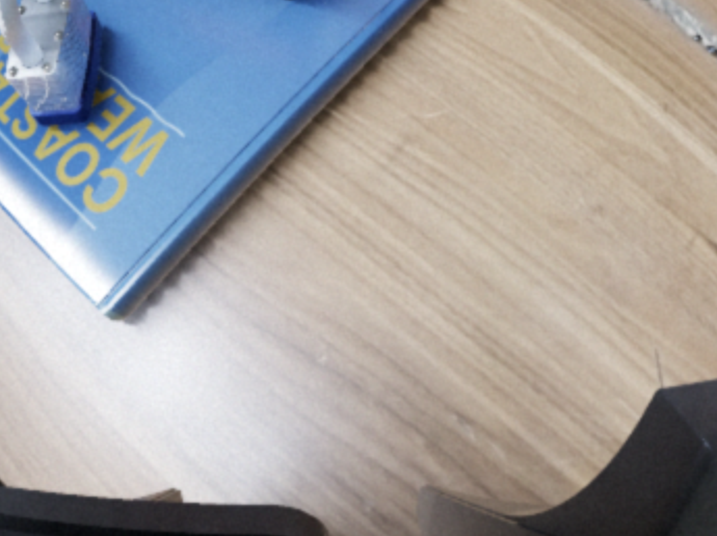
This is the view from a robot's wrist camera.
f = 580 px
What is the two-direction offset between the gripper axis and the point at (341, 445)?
Right 18 mm, down 34 mm
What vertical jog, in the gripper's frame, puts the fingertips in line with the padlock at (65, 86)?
Up 98 mm
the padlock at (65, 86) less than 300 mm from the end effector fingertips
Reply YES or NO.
YES
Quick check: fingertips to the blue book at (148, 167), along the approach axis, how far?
109 mm
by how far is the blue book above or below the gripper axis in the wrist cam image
Up 63 mm
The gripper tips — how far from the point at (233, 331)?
92 mm
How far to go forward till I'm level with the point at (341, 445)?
58 mm
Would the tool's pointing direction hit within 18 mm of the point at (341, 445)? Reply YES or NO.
NO
